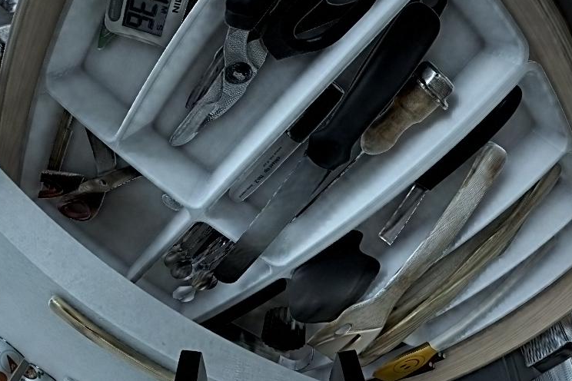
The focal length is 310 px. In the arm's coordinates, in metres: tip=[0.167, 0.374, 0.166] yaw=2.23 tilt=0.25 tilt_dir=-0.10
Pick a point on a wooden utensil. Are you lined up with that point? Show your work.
Wooden utensil: pixel (437, 243)
Where the gripper would land: (300, 165)
Error right in the picture ≈ 0.126 m
Error up in the picture ≈ -0.064 m
Picture right, in the arm's axes = (cos(yaw), sin(yaw)) = (cos(2.23), sin(2.23)) = (-0.612, 0.790)
Picture up, in the arm's axes = (-sin(yaw), cos(yaw)) = (-0.790, -0.612)
Move = error right * picture right + error up * picture up = 0.126 * (-0.612, 0.790) + (-0.064) * (-0.790, -0.612) = (-0.027, 0.139) m
Target = tip + move = (0.167, 0.374) + (-0.027, 0.139) = (0.140, 0.513) m
Length of the move = sqrt((-0.027)^2 + 0.139^2) = 0.142 m
Lined up (within 0.02 m)? 0.142 >= 0.02, so no
